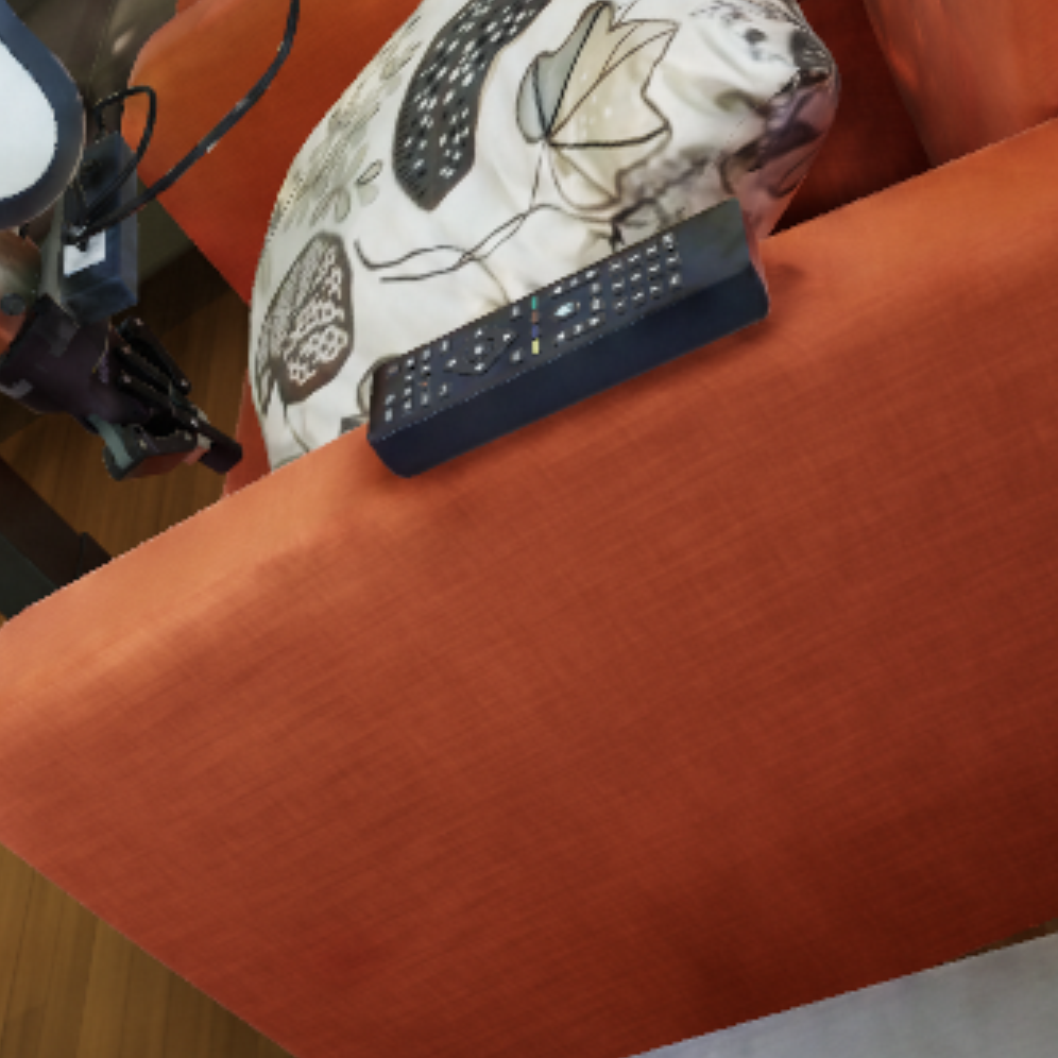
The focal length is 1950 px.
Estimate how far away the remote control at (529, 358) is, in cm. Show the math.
True size ≈ 16.4 cm
Opposite edges: (366, 434), (761, 251)
Apparent size = √((761 - 366)² + (434 - 251)²) = 435 px
Distance = focal length · true size / apparent size = 1950 · 16.4 / 435 = 73.5 cm
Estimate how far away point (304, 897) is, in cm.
93.0
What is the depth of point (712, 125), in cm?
84.4
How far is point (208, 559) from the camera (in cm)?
81.8
